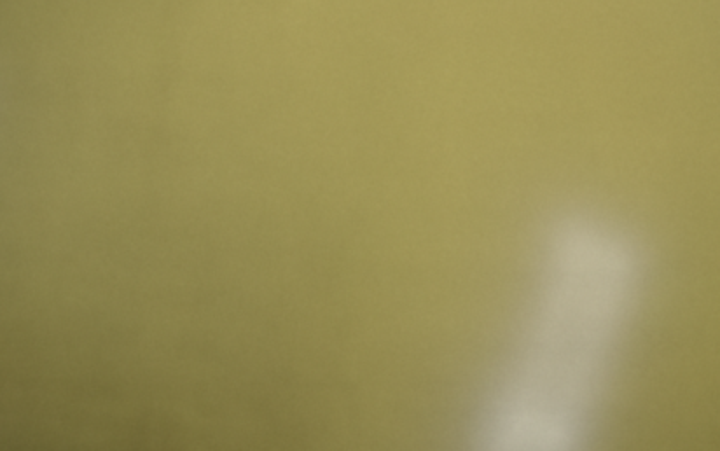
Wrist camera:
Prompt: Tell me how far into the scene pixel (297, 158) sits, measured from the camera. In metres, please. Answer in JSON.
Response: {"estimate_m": 0.07}

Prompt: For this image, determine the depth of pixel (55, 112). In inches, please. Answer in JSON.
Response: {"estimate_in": 3}

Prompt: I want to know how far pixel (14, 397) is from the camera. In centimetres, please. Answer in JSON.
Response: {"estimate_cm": 7}

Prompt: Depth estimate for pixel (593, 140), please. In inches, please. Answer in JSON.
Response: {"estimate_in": 3}

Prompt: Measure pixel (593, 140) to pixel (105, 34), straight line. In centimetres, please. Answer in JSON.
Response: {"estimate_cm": 2}

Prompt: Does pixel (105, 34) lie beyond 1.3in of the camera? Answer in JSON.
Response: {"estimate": true}

